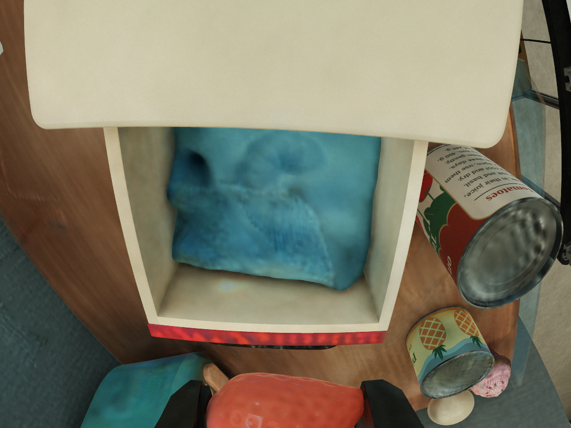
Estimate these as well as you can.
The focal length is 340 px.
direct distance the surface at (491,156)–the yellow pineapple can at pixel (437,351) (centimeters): 14.8
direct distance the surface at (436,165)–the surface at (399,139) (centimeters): 7.2
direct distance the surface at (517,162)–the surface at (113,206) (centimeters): 28.2
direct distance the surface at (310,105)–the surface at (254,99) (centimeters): 1.4
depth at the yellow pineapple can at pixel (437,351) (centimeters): 22.7
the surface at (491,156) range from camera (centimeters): 19.4
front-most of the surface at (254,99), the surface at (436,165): surface at (254,99)
